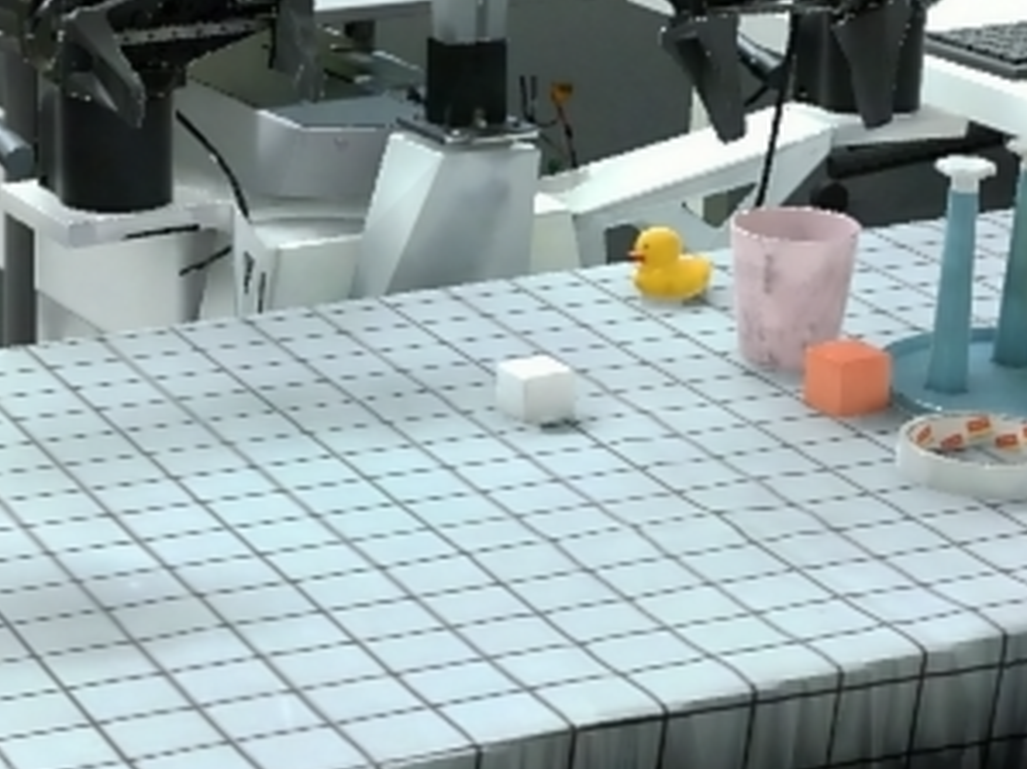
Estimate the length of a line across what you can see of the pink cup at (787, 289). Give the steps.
Real size ≈ 6.7 cm
Endpoints: (734, 289), (850, 289)
Size in pixels = 850 - 734 = 116 px
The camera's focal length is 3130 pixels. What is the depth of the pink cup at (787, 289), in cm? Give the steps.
Distance = focal length * real size / size in pixels = 3130 * 6.7 / 116 = 180.8 cm
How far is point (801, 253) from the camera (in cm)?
178.7
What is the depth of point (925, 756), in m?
1.459
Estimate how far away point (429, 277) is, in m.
2.171
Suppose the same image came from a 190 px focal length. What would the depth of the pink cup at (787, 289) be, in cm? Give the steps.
Distance = focal length * real size / size in pixels = 190 * 6.7 / 116 = 11.0 cm
